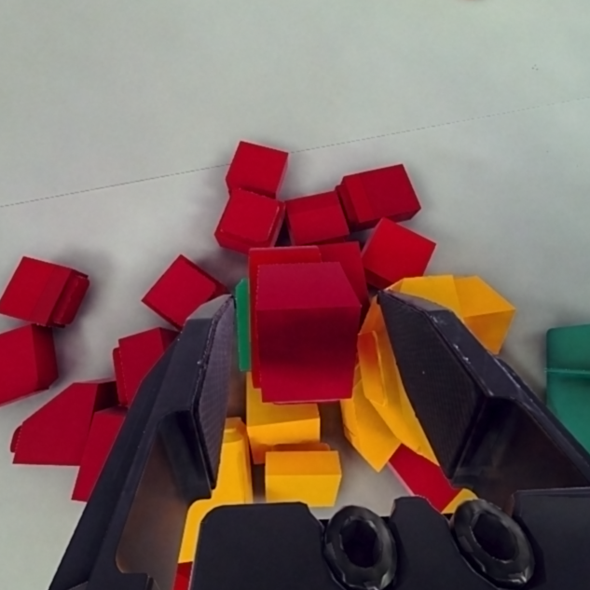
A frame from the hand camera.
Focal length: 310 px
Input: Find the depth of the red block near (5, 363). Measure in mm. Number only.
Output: 152
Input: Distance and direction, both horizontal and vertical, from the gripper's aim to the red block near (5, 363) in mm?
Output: left by 143, down by 57
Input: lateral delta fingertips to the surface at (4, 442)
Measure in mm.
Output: left by 148
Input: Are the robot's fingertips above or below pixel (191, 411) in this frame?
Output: above
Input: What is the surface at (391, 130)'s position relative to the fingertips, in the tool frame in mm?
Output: right by 73, up by 41, forward by 143
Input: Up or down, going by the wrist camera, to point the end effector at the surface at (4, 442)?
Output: down
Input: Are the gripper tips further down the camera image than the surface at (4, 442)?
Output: no
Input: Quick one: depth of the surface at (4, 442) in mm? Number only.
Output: 156
